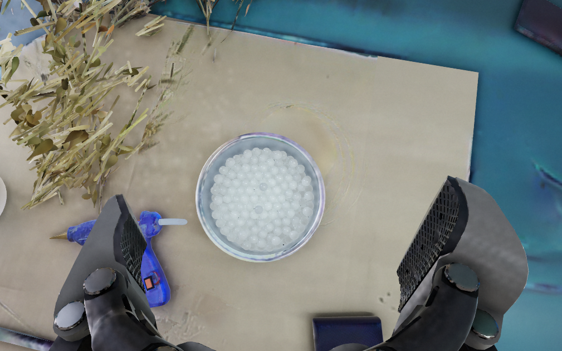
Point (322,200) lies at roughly 268 millimeters from the camera.
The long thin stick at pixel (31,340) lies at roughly 296 millimeters from the camera.
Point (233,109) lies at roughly 354 millimeters from the camera.
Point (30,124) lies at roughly 281 millimeters from the camera.
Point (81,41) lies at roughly 374 millimeters from the camera.
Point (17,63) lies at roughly 262 millimeters from the camera.
